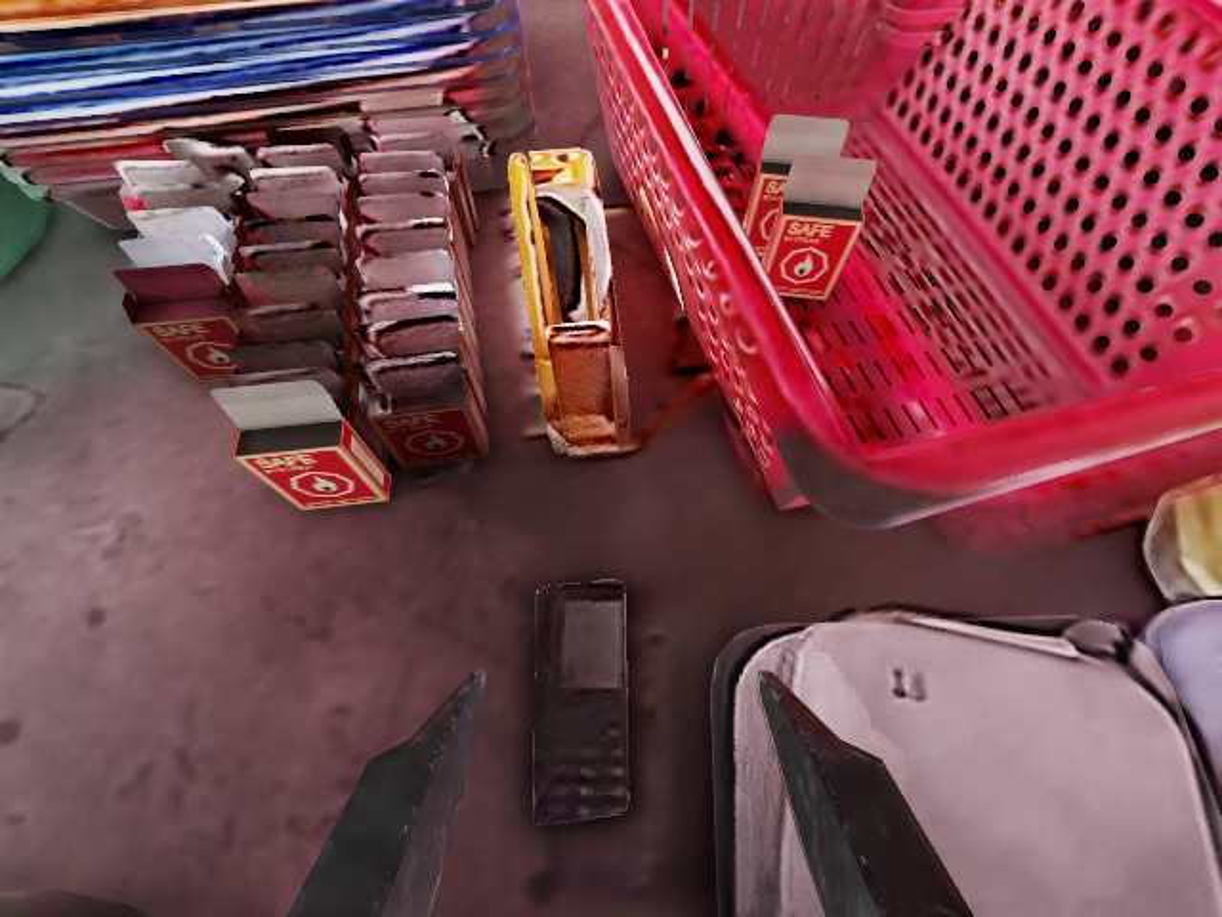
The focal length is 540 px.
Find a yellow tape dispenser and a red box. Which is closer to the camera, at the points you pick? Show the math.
Yellow tape dispenser: pixel (579, 362), depth: about 30.6 cm
Red box: pixel (823, 209), depth: about 39.4 cm
Depths: 30.6 < 39.4
Closer to the camera: yellow tape dispenser
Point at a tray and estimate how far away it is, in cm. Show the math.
Location: (386, 54)
Edge pixels: (21, 103), (522, 27)
Apparent size = sqrt((522 - 21)^2 + (103 - 27)^2) = 507 px
Physical size: about 35.5 cm
Depth = focal length * physical size / apparent size = 540 * 35.5 / 507 = 37.8 cm
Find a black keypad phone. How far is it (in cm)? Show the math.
Location: (596, 614)
Edge pixels: (535, 702), (628, 702)
Apparent size = 628 - 535 = 93 px
Physical size: about 5.1 cm
Depth = focal length * physical size / apparent size = 540 * 5.1 / 93 = 29.6 cm
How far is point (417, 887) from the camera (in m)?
0.084
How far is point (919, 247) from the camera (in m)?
0.482
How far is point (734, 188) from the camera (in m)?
0.518
